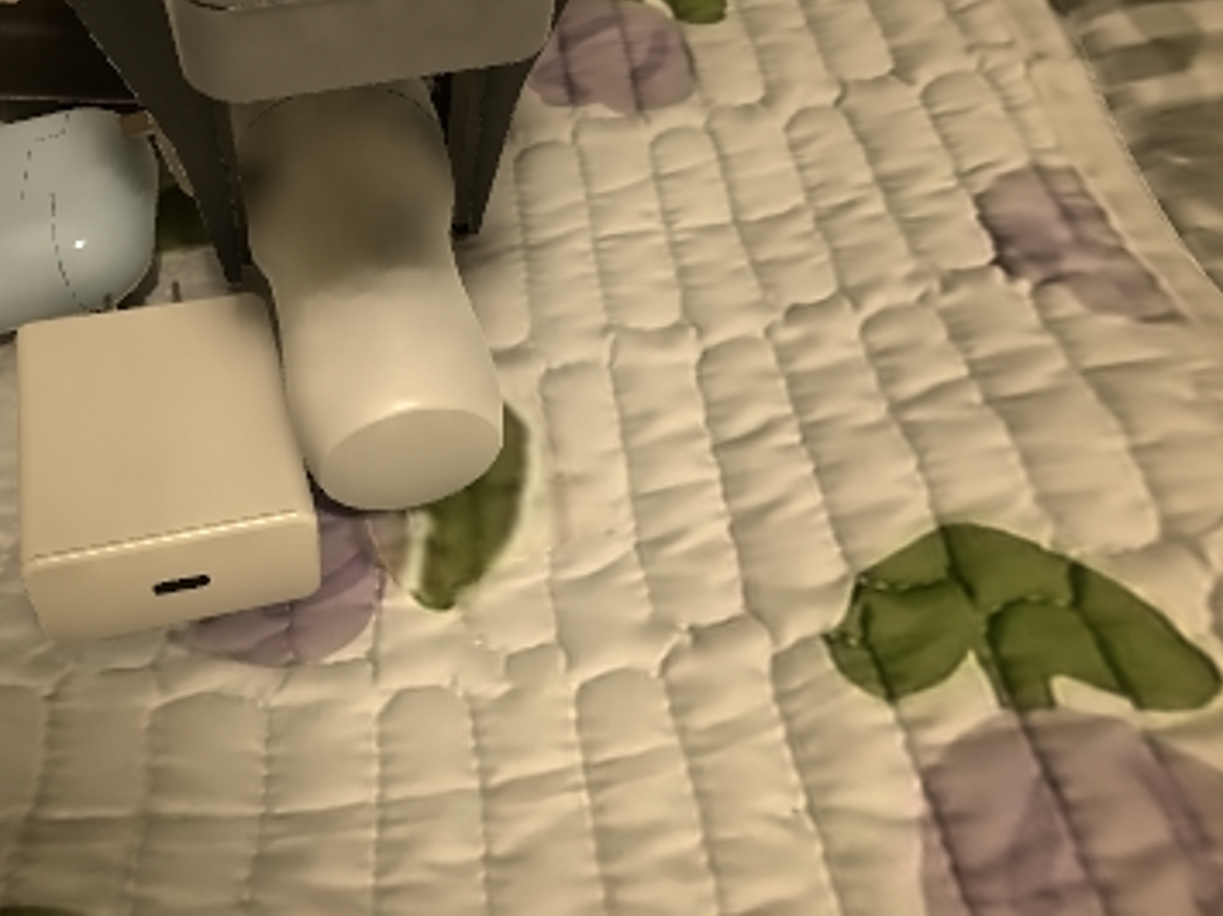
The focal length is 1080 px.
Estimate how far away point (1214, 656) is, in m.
0.149
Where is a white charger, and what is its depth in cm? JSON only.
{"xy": [167, 463], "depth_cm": 17.0}
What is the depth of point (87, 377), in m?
0.181
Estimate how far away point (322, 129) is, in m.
0.191
